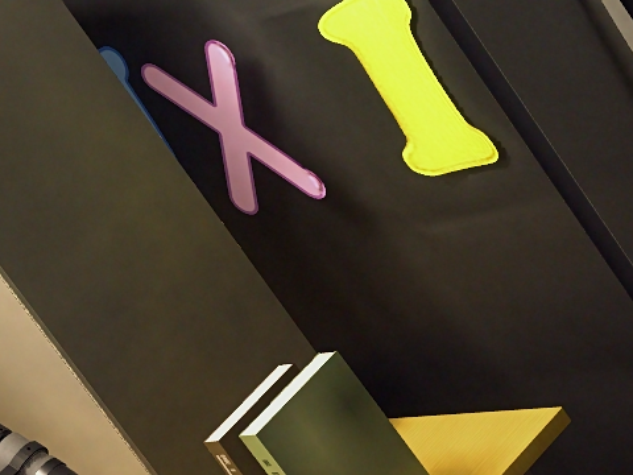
Q1. What's the camera depth reading for the spot at pixel (540, 443), in metres? Round it.
A1. 4.1 m

Q2. What's the range from the camera to the spot at pixel (346, 70), in metres? Round it.
A2. 4.2 m

Q3. How far is the spot at pixel (168, 380) from where the picture was taken, in metres? Round it.
A3. 4.2 m

Q4. Report the depth value at the spot at pixel (289, 44). Measure in metres. Round it.
A4. 4.3 m

